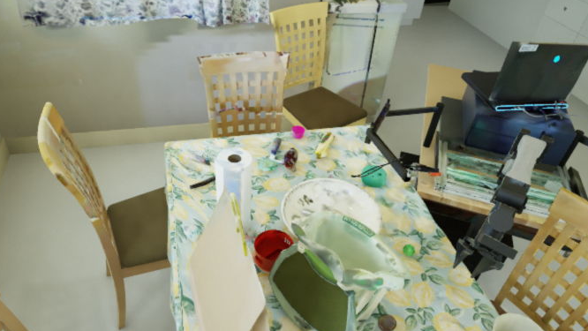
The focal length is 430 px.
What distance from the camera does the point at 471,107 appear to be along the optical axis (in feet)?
6.052

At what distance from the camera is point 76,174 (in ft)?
5.060

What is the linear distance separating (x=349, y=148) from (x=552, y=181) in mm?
798

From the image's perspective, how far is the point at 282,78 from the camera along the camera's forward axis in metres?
2.052

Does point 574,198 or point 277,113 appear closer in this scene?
point 574,198

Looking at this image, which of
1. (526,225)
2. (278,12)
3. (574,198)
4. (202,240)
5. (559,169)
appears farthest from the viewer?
(278,12)

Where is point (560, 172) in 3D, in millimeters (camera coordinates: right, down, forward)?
(1066, 28, 1735)

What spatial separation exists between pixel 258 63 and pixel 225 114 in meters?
0.285

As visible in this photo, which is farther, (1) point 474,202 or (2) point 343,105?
(2) point 343,105

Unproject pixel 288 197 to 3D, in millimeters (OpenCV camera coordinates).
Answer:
(-20, 107, 1459)

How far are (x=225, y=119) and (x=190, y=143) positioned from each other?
14.62 inches

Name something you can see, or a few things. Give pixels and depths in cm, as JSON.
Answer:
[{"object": "laptop", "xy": [543, 78], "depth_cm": 169.7}, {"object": "paper bag", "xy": [221, 261], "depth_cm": 100.3}, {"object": "compost bin", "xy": [312, 277], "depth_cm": 108.0}]

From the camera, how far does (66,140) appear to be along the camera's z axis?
5.151 feet

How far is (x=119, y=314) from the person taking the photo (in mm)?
1821

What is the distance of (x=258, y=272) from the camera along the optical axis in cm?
128.8

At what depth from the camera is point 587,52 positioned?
65.17 inches

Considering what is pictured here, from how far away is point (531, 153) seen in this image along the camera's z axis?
4.023ft

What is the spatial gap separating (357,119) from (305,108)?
12.72 inches
